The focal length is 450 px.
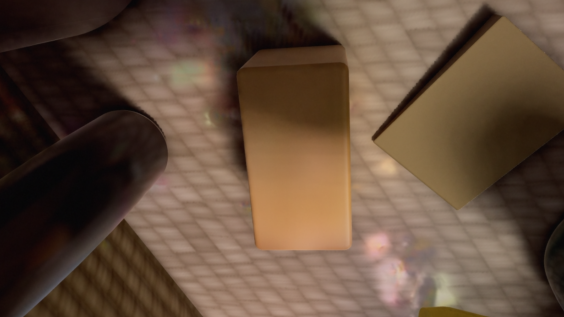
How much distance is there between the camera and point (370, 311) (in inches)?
8.51

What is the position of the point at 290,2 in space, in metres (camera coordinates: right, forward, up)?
(0.003, 0.168, 0.058)

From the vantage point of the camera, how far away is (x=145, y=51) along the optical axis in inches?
7.12

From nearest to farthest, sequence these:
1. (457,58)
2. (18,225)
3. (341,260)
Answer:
(18,225) < (457,58) < (341,260)

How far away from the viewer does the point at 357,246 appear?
8.02 inches

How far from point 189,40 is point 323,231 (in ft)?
0.30

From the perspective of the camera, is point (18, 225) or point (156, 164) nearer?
point (18, 225)

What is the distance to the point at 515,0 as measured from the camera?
0.16m

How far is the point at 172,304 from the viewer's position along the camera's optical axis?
214 mm

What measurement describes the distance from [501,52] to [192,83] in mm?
116

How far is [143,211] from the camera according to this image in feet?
0.69

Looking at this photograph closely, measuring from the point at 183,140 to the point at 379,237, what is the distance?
0.10m

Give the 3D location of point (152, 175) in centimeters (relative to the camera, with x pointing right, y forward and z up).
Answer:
(-5.1, 17.7, -0.7)

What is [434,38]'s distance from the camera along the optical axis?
0.549ft

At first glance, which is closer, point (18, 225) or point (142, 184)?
point (18, 225)

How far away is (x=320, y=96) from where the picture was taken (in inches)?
5.46
